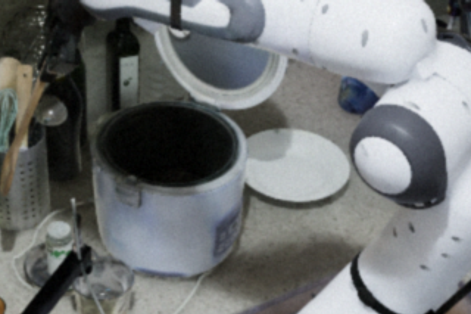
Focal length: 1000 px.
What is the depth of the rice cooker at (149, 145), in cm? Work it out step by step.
Physical size ~ 23.8 cm
Edge pixels: (100, 145), (238, 145)
Size in the image = 238 - 100 = 138 px
Distance = focal length * physical size / size in the image = 1000 * 23.8 / 138 = 172.5 cm
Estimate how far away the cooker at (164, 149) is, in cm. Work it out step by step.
Physical size ~ 27.3 cm
Edge pixels: (95, 129), (245, 173)
Size in the image = sqrt((245 - 95)**2 + (173 - 129)**2) = 156 px
Distance = focal length * physical size / size in the image = 1000 * 27.3 / 156 = 175.0 cm
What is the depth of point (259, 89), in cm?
174.7
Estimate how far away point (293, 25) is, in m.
1.067
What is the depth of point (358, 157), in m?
1.042
